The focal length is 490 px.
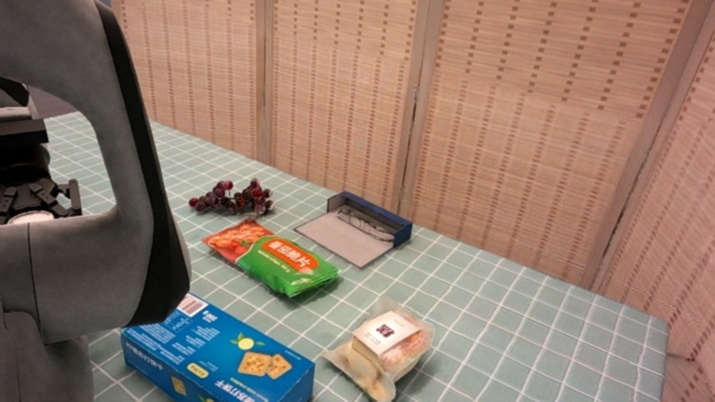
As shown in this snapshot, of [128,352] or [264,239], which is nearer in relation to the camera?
[128,352]

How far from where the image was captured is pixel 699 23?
834mm

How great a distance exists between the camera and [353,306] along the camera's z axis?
701 millimetres

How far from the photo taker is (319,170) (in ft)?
4.527

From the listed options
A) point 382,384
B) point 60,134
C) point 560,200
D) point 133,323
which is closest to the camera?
point 133,323

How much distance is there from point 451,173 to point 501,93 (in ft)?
0.727

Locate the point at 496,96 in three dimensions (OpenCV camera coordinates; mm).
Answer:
(298, -225, 1043)

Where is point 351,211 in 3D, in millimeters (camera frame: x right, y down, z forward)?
(-12, 20, 931)

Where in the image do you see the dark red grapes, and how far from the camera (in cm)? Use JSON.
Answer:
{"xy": [209, 200], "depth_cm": 86.9}

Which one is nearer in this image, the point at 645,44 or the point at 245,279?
the point at 245,279

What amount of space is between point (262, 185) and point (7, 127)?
442 mm

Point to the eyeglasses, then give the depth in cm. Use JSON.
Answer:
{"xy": [348, 217], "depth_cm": 88.6}

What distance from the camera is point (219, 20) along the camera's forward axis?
4.399 feet

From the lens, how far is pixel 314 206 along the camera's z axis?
3.100 ft

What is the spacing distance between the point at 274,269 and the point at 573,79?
0.688 metres

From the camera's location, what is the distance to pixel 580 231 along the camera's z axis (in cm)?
105.0

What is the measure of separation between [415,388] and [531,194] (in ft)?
2.093

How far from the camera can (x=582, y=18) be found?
0.915 m

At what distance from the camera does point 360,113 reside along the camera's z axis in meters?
1.236
